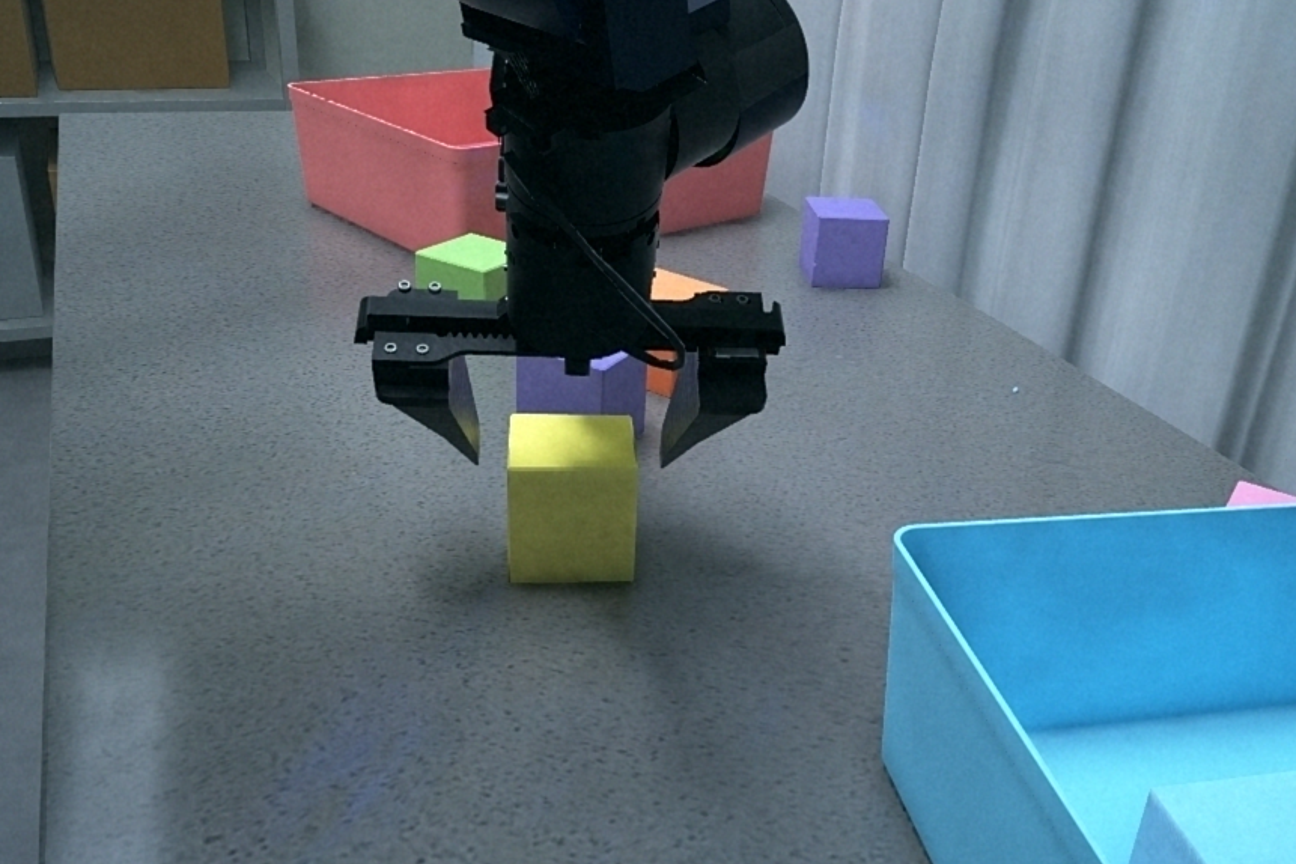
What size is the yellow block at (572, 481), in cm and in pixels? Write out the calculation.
Physical size ≈ 7.8 cm
Opposite edges: (572, 415), (572, 582)
Size in the image = 582 - 415 = 167 px
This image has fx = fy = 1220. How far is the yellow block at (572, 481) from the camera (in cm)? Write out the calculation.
Distance from the camera = focal length × physical size / size in the image = 1220 × 7.8 / 167 = 57.0 cm
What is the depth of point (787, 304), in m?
0.92
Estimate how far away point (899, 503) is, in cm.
65.3
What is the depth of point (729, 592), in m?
0.56
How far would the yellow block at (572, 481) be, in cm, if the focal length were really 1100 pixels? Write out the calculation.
Distance from the camera = focal length × physical size / size in the image = 1100 × 7.8 / 167 = 51.4 cm
